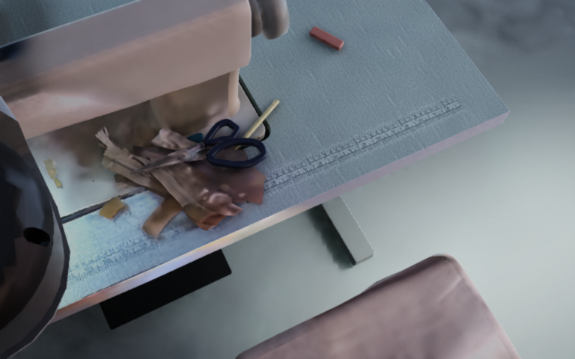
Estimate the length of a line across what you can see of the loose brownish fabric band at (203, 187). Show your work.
Physical size ≈ 3.6 cm
Opposite edges: (194, 199), (210, 179)
Size in the image = √((210 - 194)² + (199 - 179)²) = 26 px
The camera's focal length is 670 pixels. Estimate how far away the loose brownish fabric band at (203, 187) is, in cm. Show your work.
Depth = focal length × physical size / size in the image = 670 × 3.6 / 26 = 92.8 cm
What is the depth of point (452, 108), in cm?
104.8
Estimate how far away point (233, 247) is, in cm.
166.6
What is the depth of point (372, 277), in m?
1.658
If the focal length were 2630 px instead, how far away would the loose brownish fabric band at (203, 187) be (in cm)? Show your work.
Depth = focal length × physical size / size in the image = 2630 × 3.6 / 26 = 364.2 cm
